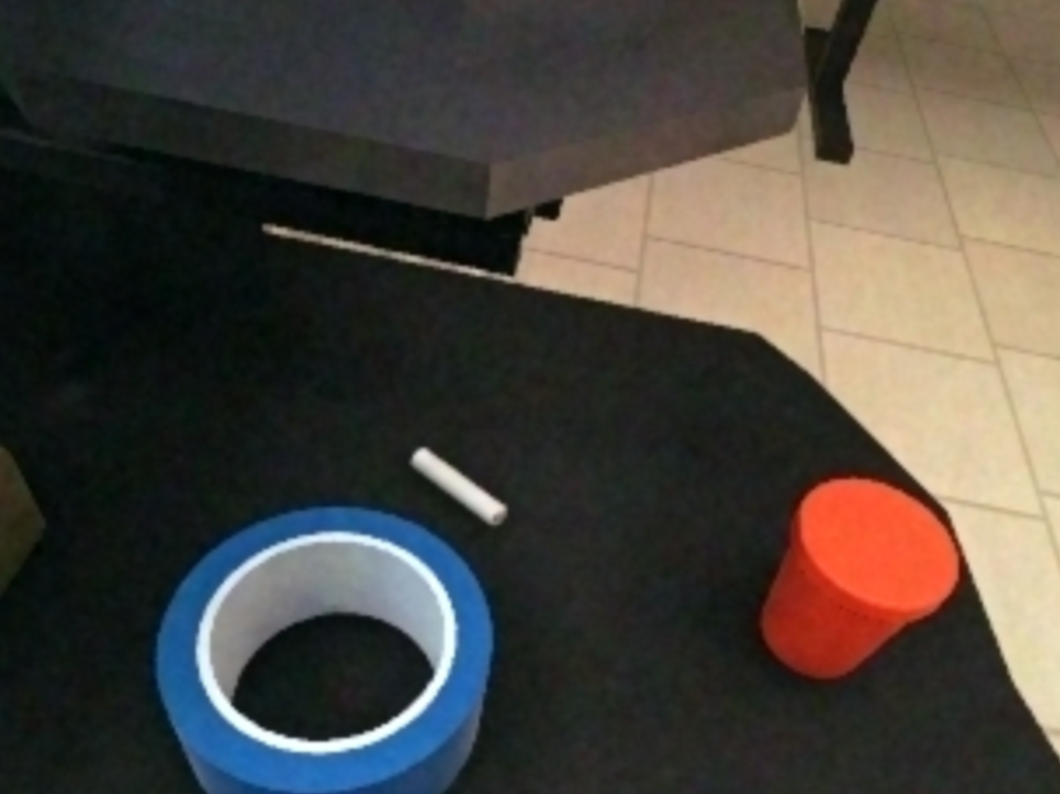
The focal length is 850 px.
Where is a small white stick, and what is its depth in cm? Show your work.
Position in the image: (498, 515)
Endpoints: (416, 455), (503, 520)
Size in the image = sqrt((503 - 416)^2 + (520 - 455)^2) = 109 px
Actual size: about 4.9 cm
Distance from the camera = focal length * actual size / size in the image = 850 * 4.9 / 109 = 38.2 cm
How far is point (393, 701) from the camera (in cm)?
30.6
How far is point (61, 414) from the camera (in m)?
0.369
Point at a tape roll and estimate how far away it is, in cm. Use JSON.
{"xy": [411, 571], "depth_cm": 29.0}
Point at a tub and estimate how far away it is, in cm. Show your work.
Position in the image: (813, 613)
Endpoints: (773, 650), (919, 504)
Size in the image = sqrt((919 - 773)^2 + (650 - 504)^2) = 206 px
Actual size: about 7.8 cm
Distance from the camera = focal length * actual size / size in the image = 850 * 7.8 / 206 = 32.2 cm
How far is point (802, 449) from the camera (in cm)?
41.9
